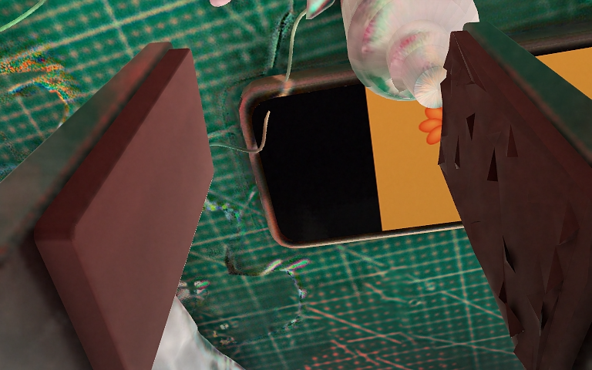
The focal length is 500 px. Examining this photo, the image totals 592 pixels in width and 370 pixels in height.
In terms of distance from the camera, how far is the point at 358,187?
19.6 centimetres

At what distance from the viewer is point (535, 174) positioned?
0.042 meters

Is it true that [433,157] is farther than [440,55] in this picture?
Yes

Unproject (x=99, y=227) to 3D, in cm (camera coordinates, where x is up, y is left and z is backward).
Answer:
(-0.3, 1.6, -4.1)

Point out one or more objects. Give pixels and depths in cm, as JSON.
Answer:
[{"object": "pale leaf", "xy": [314, 5], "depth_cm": 16.2}]

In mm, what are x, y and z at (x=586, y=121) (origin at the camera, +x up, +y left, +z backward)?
(5, -25, -43)

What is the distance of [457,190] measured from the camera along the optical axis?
68mm

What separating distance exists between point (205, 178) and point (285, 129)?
10.9 centimetres

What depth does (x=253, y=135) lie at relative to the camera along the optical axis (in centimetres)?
18.5

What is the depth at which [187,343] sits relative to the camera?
21.8 centimetres

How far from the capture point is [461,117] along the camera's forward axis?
6.4cm

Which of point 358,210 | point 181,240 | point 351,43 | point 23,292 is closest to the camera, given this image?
point 23,292

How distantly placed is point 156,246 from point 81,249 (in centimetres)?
1.6

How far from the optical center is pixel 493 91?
0.172ft

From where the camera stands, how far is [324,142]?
185mm

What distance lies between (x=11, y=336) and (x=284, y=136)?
15.4cm

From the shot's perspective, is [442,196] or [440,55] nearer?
[440,55]

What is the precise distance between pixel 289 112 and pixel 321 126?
13mm
